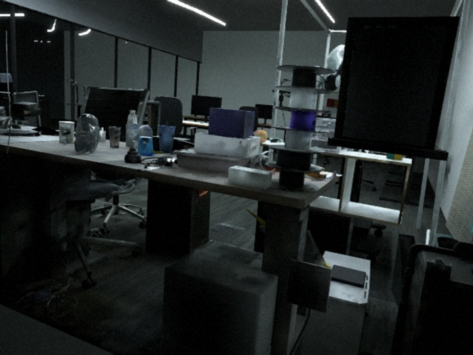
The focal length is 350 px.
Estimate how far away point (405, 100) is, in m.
0.932
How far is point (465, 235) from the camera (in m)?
2.370
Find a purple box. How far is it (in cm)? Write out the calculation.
Location: (225, 120)
Opposite edges: (229, 136), (232, 109)
Size in the image = √((232 − 229)² + (136 − 109)²) = 27 px
Actual size ≈ 10.9 cm
Distance = focal length × actual size / size in the image = 350 × 10.9 / 27 = 141.3 cm
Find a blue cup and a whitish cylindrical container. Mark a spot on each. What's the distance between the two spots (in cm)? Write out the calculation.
Blue cup: pixel (165, 137), depth ≈ 176.8 cm
Whitish cylindrical container: pixel (65, 129), depth ≈ 179.0 cm
Gap across the image ≈ 51.6 cm
Depth gap = 179.0 − 176.8 = 2.2 cm
Straight-line distance = √(gap across the image² + depth gap²) = √(51.6² + 2.2²) = 51.6 cm
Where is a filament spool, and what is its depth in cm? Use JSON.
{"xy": [303, 120], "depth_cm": 119.4}
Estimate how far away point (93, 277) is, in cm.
191.5
